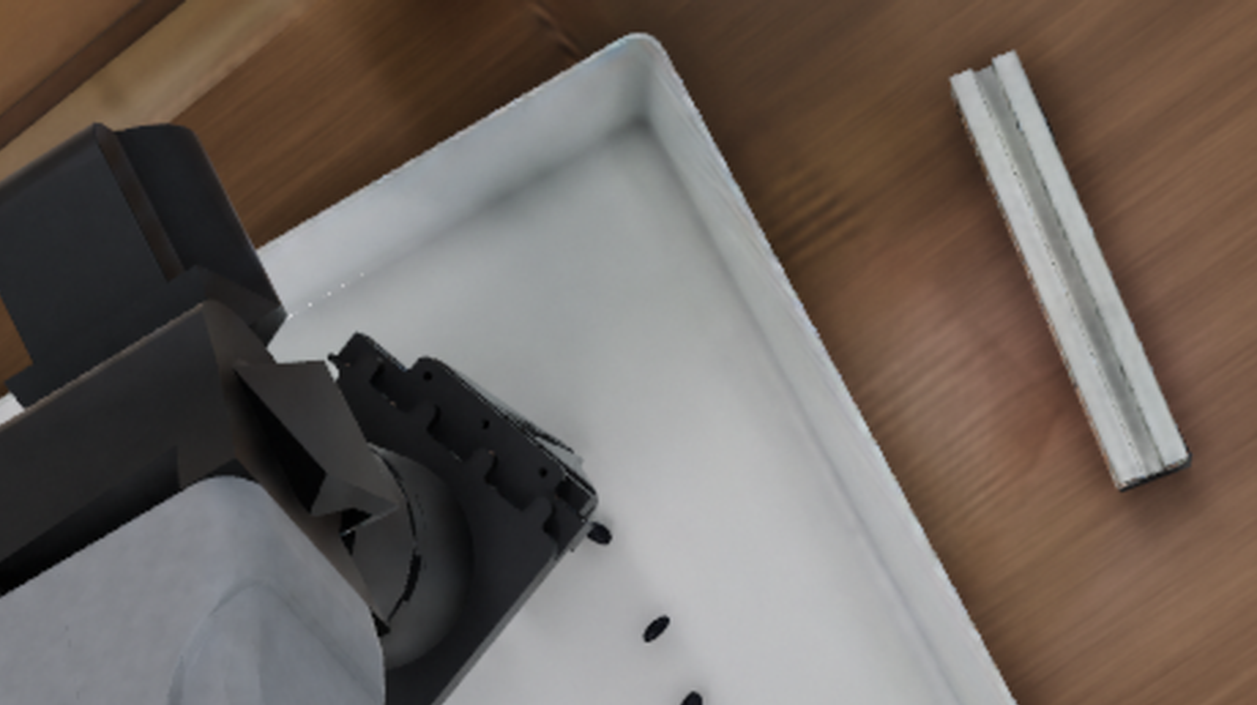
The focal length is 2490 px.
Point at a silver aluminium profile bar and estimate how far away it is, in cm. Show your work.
Pixel: (1113, 364)
Endpoints: (981, 68), (1156, 478)
Size in the image = sqrt((1156 - 981)^2 + (478 - 68)^2) = 446 px
Physical size ≈ 12.4 cm
Distance = focal length * physical size / size in the image = 2490 * 12.4 / 446 = 69.2 cm
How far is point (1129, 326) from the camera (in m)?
0.675
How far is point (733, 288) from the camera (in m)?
0.726
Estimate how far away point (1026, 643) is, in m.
0.702
